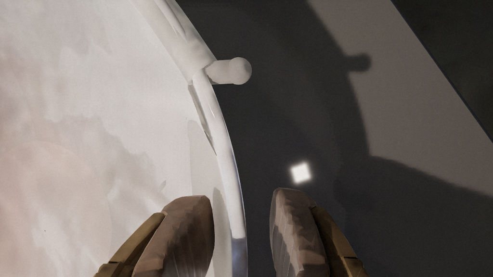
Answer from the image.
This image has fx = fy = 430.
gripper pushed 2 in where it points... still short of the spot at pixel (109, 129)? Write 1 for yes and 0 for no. 1
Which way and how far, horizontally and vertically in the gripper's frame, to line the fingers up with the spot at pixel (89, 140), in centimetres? 8.4 cm left / 1.3 cm down.
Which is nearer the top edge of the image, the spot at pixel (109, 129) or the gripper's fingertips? The spot at pixel (109, 129).
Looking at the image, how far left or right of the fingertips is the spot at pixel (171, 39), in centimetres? 2.3 cm left.
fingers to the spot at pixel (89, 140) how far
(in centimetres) About 11.1 cm.
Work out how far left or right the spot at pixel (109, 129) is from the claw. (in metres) 0.070 m left.
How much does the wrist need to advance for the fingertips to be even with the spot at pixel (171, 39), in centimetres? About 1.0 cm.
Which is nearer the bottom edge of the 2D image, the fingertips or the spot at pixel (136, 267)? The spot at pixel (136, 267).
